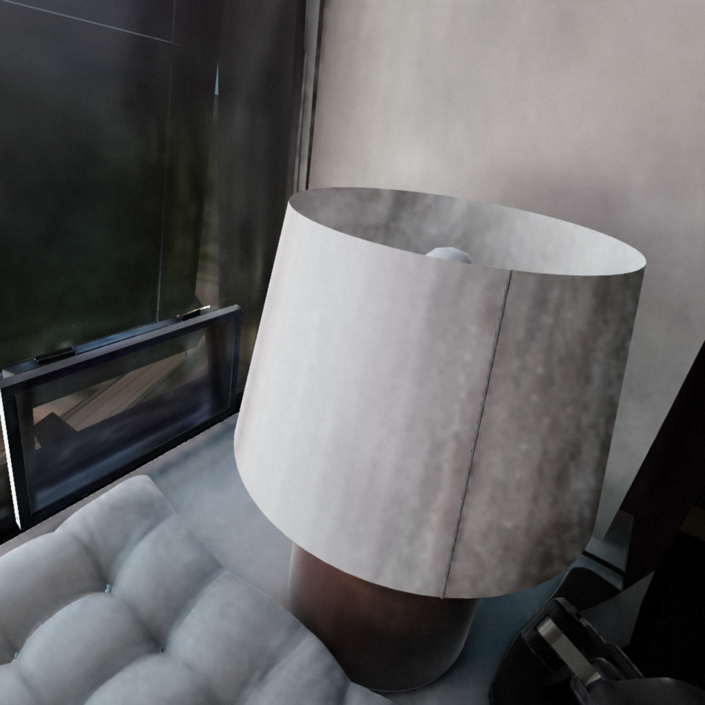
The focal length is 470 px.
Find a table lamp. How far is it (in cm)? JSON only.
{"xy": [500, 416], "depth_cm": 21.6}
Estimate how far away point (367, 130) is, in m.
0.534
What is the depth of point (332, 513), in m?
0.243
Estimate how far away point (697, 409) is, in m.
1.146
